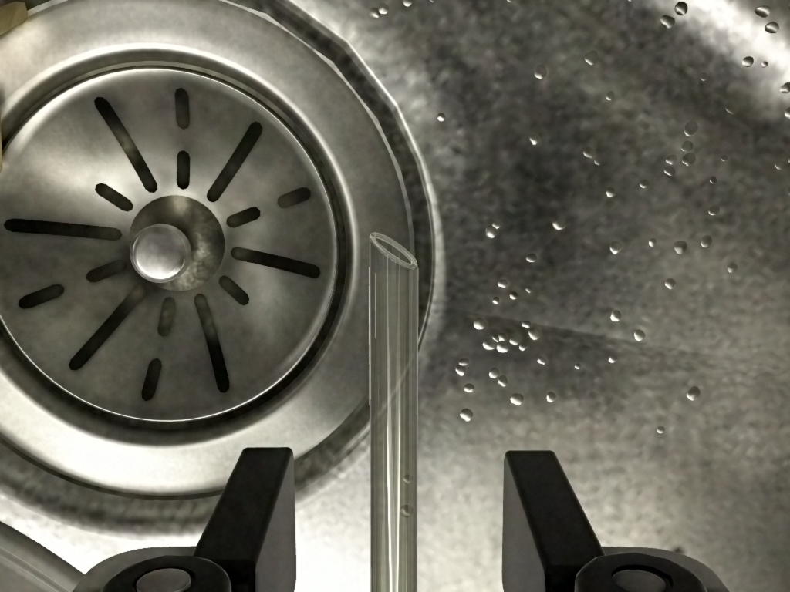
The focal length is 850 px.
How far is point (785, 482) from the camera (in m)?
0.189
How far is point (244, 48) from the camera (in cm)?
18.1
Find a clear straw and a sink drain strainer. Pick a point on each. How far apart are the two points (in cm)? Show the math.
Clear straw: pixel (384, 389), depth ≈ 17.7 cm
Sink drain strainer: pixel (156, 261), depth ≈ 19.0 cm
Gap in the image plane ≈ 5.8 cm
Depth gap = 19.0 - 17.7 = 1.3 cm
Distance = √(gap in the image plane² + depth gap²) = √(5.8² + 1.3²) = 5.9 cm
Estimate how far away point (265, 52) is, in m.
0.181
